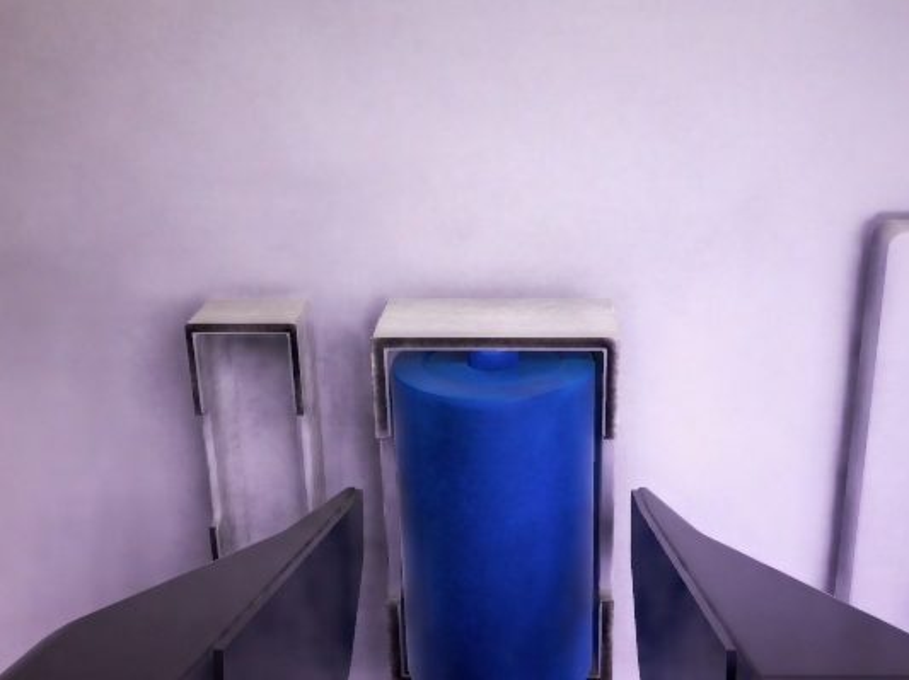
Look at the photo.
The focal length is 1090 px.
Q1. Compute the x-y correction (end-effector frame, no approach) needed to point the gripper at pixel (764, 307).
A1. 1.8 in to the right / 1.4 in up.

Q2. Along the hand's own axes, what displacement gets it to pixel (894, 418)?
A2. 2.7 in to the right / 0.6 in up / 0.4 in forward.

Q3. How big is the gap between the gripper tips and pixel (227, 549)?
A3. 2.1 in.

